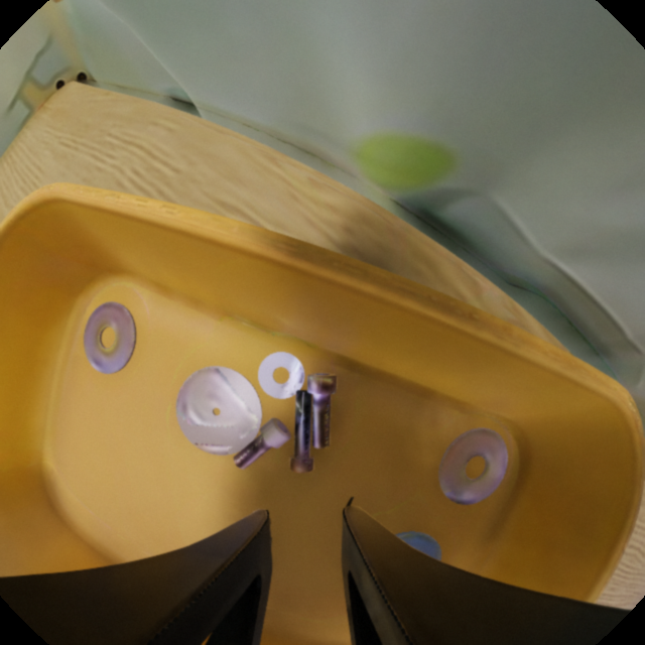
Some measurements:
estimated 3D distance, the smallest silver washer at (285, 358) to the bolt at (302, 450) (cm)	3.3
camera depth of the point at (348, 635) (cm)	8.1
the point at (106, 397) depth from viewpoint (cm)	9.9
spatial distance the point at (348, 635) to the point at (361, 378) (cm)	13.2
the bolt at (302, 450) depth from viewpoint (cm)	9.2
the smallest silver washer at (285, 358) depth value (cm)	10.1
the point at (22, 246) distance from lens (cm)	6.2
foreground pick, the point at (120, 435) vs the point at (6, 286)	point at (6, 286)
